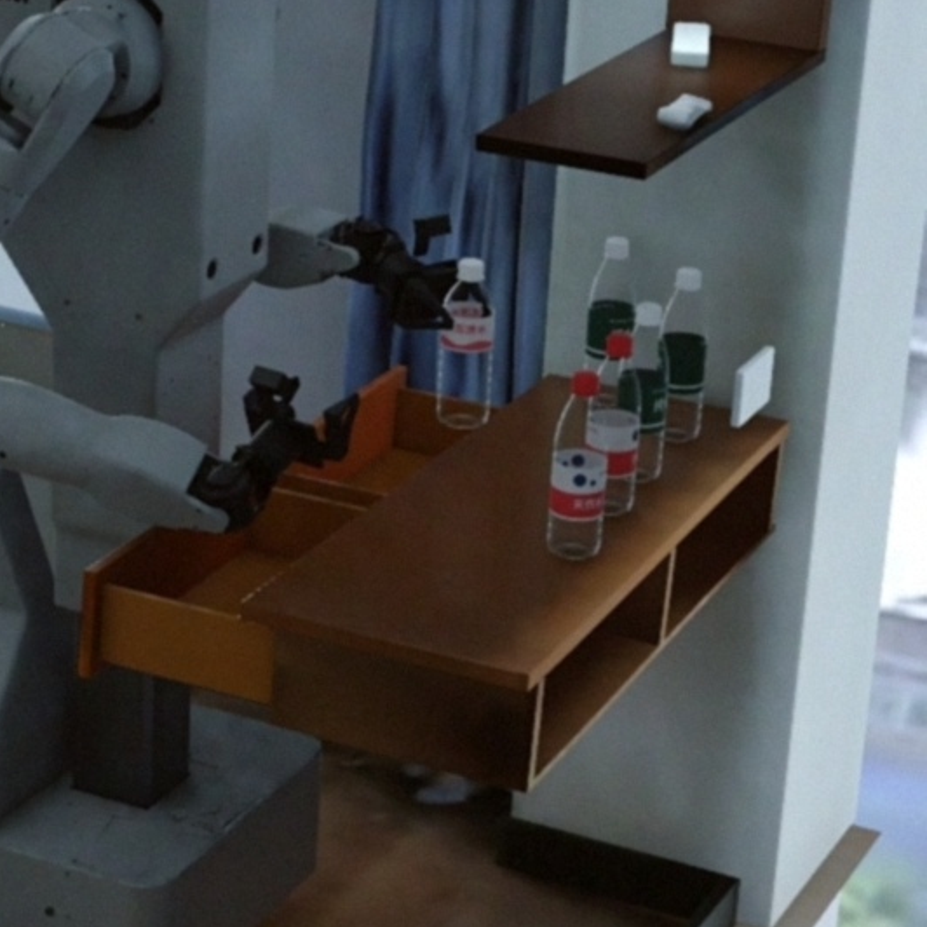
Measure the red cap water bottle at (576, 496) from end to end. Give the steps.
Physical size ≈ 19.7 cm
Edge pixels: (572, 559), (585, 397)
Apparent size = √((585 - 572)² + (559 - 397)²) = 163 px
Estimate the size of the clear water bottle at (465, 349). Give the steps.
Physical size ≈ 18.9 cm
Edge pixels: (461, 428), (470, 282)
Apparent size = √((470 - 461)² + (428 - 282)²) = 146 px
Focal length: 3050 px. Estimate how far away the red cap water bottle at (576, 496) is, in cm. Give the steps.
Depth = focal length · physical size / apparent size = 3050 · 19.7 / 163 = 368.6 cm
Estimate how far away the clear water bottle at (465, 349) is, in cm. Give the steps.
Depth = focal length · physical size / apparent size = 3050 · 18.9 / 146 = 394.8 cm
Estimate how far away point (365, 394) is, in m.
4.169
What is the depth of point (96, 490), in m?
3.629
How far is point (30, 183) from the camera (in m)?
3.596
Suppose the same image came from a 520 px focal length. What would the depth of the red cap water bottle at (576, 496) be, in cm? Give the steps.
Depth = focal length · physical size / apparent size = 520 · 19.7 / 163 = 62.8 cm
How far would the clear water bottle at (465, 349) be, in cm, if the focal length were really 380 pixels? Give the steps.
Depth = focal length · physical size / apparent size = 380 · 18.9 / 146 = 49.2 cm
